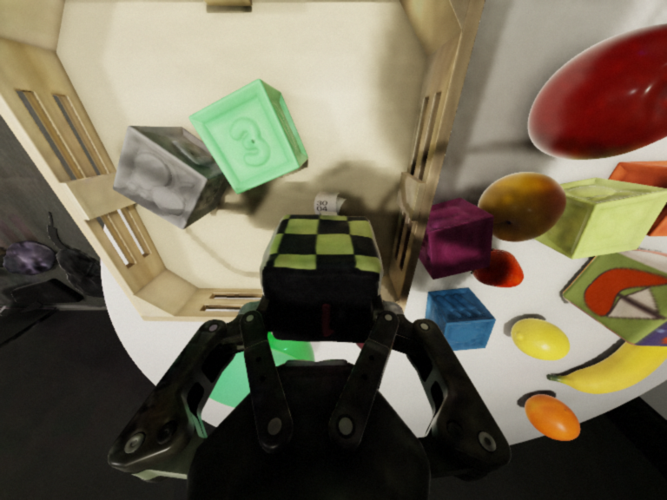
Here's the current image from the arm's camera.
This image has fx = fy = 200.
the yellow fruit at [532, 204] distance to camera ... 15.8 cm
point [59, 212] z distance from camera ... 101.6 cm
range to point [454, 160] ... 19.4 cm
the green block at [251, 113] depth estimate ... 13.3 cm
Euclidean point [59, 212]–the gray block at [192, 180] ... 154.1 cm
distant one of point [472, 177], the red apple at [564, 123] ... point [472, 177]
